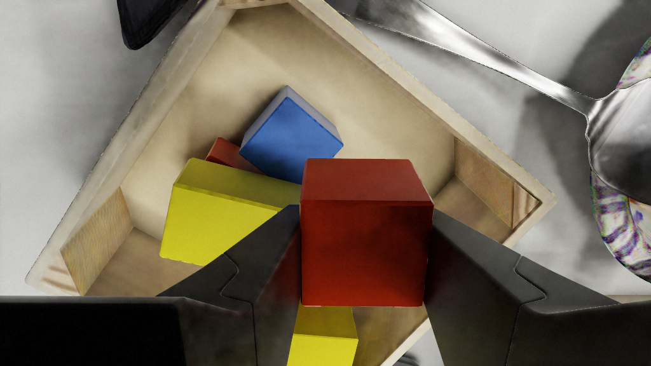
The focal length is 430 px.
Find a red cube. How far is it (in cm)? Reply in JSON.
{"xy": [381, 206], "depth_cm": 9.0}
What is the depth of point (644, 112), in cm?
16.5
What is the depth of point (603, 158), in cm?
17.1
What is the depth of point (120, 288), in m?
0.16
